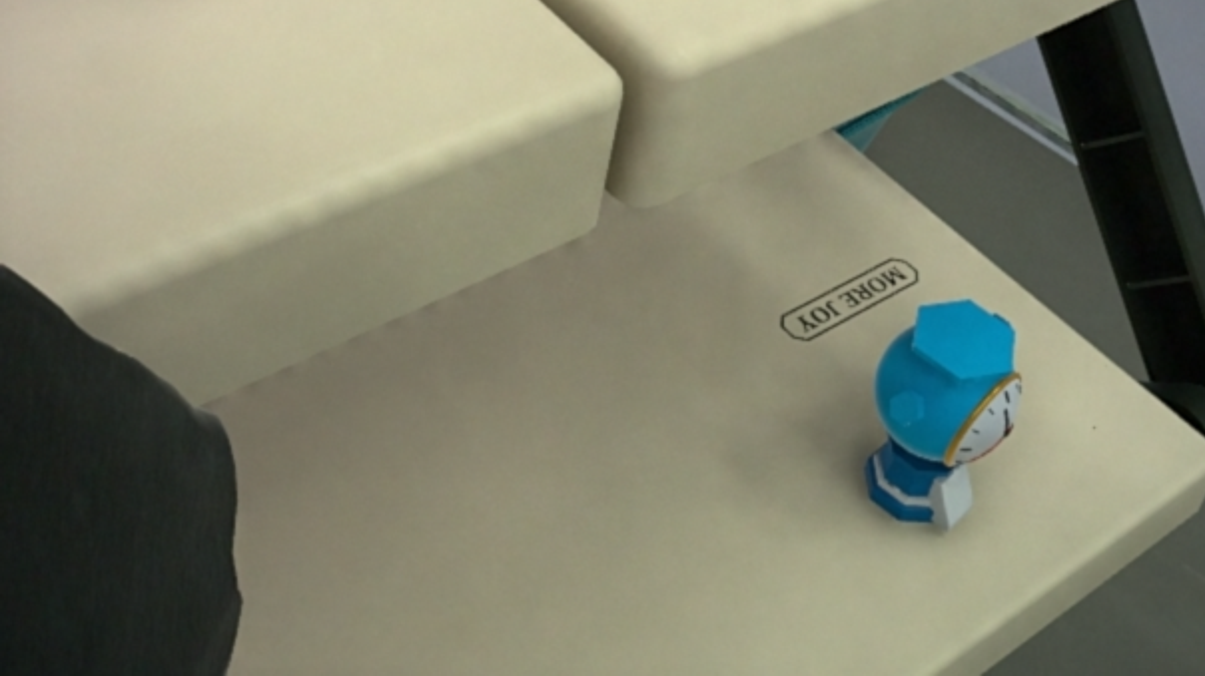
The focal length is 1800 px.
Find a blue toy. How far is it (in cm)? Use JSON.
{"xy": [940, 371], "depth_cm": 36.1}
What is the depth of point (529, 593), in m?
0.357
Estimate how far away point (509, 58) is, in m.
0.157
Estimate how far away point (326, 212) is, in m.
0.141
